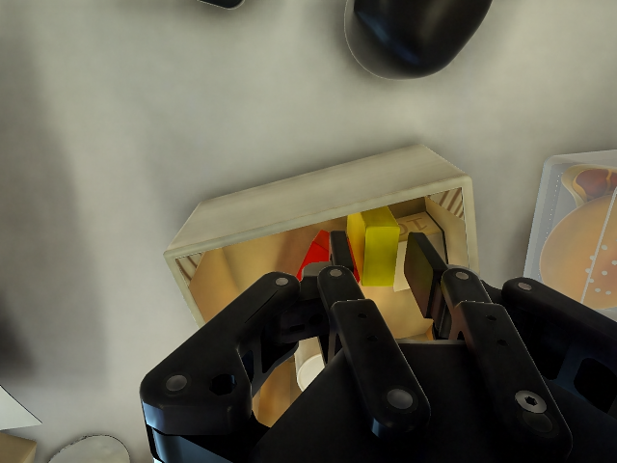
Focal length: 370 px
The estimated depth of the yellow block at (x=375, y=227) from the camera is 15.3 centimeters.
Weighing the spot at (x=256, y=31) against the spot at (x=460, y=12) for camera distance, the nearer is the spot at (x=460, y=12).
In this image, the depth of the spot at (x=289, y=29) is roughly 17.8 centimeters.
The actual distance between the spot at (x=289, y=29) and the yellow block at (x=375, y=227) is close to 10.6 centimeters.
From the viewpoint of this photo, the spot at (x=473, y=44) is 18.3 centimeters away.
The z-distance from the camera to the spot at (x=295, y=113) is 19.4 centimeters.
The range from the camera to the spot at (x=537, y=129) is 20.0 centimeters.
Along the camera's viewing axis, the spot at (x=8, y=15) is 17.4 centimeters out.
